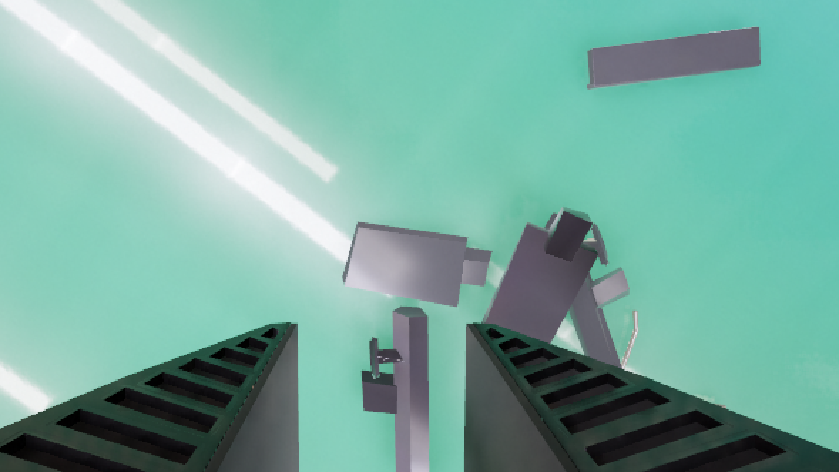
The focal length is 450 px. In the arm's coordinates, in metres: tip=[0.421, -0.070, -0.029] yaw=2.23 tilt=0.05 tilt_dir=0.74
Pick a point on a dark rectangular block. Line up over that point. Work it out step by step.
Dark rectangular block: at (551, 257)
Going straight down, the gripper lands at: (377, 316)
Gap right in the picture ≈ 0.039 m
Gap up in the picture ≈ 0.018 m
Picture right, in the arm's axes = (cos(yaw), sin(yaw)) = (cos(2.23), sin(2.23)) = (-0.612, 0.790)
Picture up, in the arm's axes = (-sin(yaw), cos(yaw)) = (-0.790, -0.612)
Move = gap right × picture right + gap up × picture up = 0.039 × (-0.612, 0.790) + 0.018 × (-0.790, -0.612) = (-0.038, 0.020) m
New position = tip + move = (0.421, -0.070) + (-0.038, 0.020) = (0.383, -0.050) m
Distance to move = √((-0.038)² + 0.020²) = 0.043 m
Lined up to begin with (within 0.02 m)? 0.043 ≥ 0.02, so no
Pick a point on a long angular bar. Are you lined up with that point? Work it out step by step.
Long angular bar: at (413, 441)
Going straight down, the gripper lands at: (377, 316)
Gap right in the picture ≈ 0.009 m
Gap up in the picture ≈ -0.028 m
Picture right, in the arm's axes = (cos(yaw), sin(yaw)) = (cos(2.23), sin(2.23)) = (-0.612, 0.790)
Picture up, in the arm's axes = (-sin(yaw), cos(yaw)) = (-0.790, -0.612)
Move = gap right × picture right + gap up × picture up = 0.009 × (-0.612, 0.790) + (-0.028) × (-0.790, -0.612) = (0.017, 0.024) m
New position = tip + move = (0.421, -0.070) + (0.017, 0.024) = (0.438, -0.046) m
Distance to move = √(0.017² + 0.024²) = 0.029 m
Lined up (within 0.02 m)? 0.029 ≥ 0.02, so no
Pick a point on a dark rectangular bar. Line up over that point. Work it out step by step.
Dark rectangular bar: at (715, 56)
Going straight down, the gripper lands at: (377, 316)
Gap right in the picture ≈ 0.078 m
Gap up in the picture ≈ 0.063 m
Picture right, in the arm's axes = (cos(yaw), sin(yaw)) = (cos(2.23), sin(2.23)) = (-0.612, 0.790)
Picture up, in the arm's axes = (-sin(yaw), cos(yaw)) = (-0.790, -0.612)
Move = gap right × picture right + gap up × picture up = 0.078 × (-0.612, 0.790) + 0.063 × (-0.790, -0.612) = (-0.098, 0.023) m
New position = tip + move = (0.421, -0.070) + (-0.098, 0.023) = (0.323, -0.047) m
Distance to move = √((-0.098)² + 0.023²) = 0.101 m
Lined up to begin with (within 0.02 m)? 0.101 ≥ 0.02, so no
